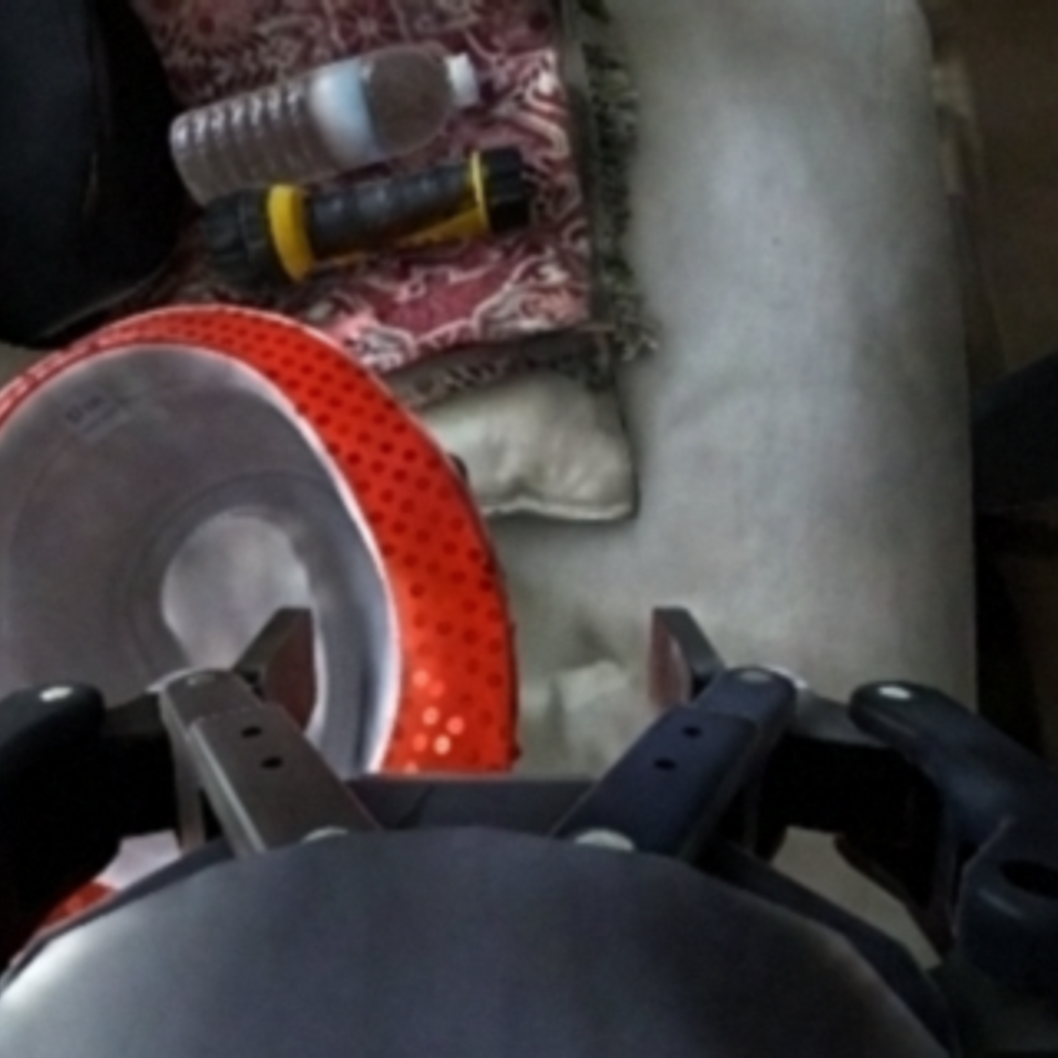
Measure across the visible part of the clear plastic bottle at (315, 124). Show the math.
Actual size ≈ 18.0 cm
Edges: (178, 167), (449, 83)
Size in the image = √((449 - 178)² + (167 - 83)²) = 284 px
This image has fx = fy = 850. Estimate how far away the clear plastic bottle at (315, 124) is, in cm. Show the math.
Depth = focal length × actual size / size in the image = 850 × 18.0 / 284 = 53.9 cm
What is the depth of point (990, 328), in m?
0.908
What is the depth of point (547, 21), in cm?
54.2
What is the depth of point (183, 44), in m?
0.565
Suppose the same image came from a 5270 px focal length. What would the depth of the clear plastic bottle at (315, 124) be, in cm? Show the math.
Depth = focal length × actual size / size in the image = 5270 × 18.0 / 284 = 334.0 cm
